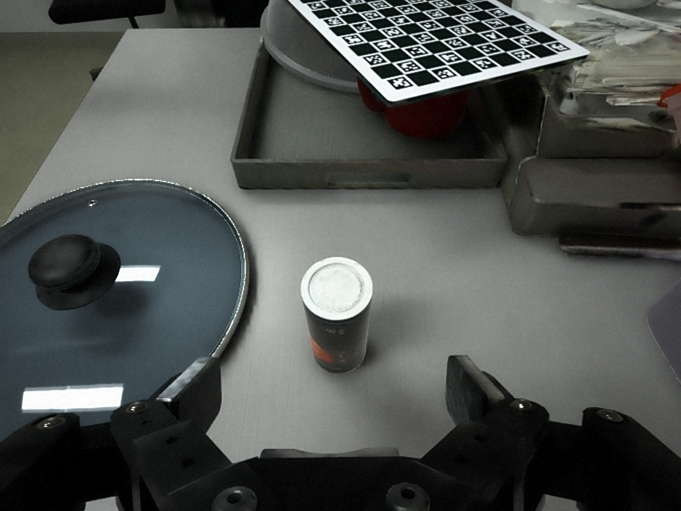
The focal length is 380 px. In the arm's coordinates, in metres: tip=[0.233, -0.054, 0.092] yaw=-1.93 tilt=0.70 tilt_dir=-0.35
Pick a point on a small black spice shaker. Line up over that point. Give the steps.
Small black spice shaker: pixel (352, 341)
Spot straight below the gripper: (337, 426)
Gap right in the image ≈ 0.009 m
Gap up in the image ≈ 0.038 m
Image right, in the arm's axes = (cos(yaw), sin(yaw)) = (cos(-1.93), sin(-1.93)) = (-0.352, -0.936)
Image up, in the arm's axes = (-sin(yaw), cos(yaw)) = (0.936, -0.352)
Move = gap right * image right + gap up * image up = 0.009 * (-0.352, -0.936) + 0.038 * (0.936, -0.352) = (0.032, -0.022) m
Goal = tip + move = (0.233, -0.054) + (0.032, -0.022) = (0.265, -0.076) m
Distance to move = sqrt(0.032^2 + (-0.022)^2) = 0.039 m
Lined up before moving (within 0.02 m)? 0.039 >= 0.02, so no
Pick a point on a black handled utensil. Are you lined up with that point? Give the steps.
Black handled utensil: pixel (575, 244)
Spot straight below the gripper: (337, 426)
Gap right in the image ≈ 0.202 m
Gap up in the image ≈ 0.143 m
Image right, in the arm's axes = (cos(yaw), sin(yaw)) = (cos(-1.93), sin(-1.93)) = (-0.352, -0.936)
Image up, in the arm's axes = (-sin(yaw), cos(yaw)) = (0.936, -0.352)
Move = gap right * image right + gap up * image up = 0.202 * (-0.352, -0.936) + 0.143 * (0.936, -0.352) = (0.063, -0.239) m
Goal = tip + move = (0.233, -0.054) + (0.063, -0.239) = (0.296, -0.293) m
Distance to move = sqrt(0.063^2 + (-0.239)^2) = 0.247 m
Lined up (within 0.02 m)? 0.247 >= 0.02, so no
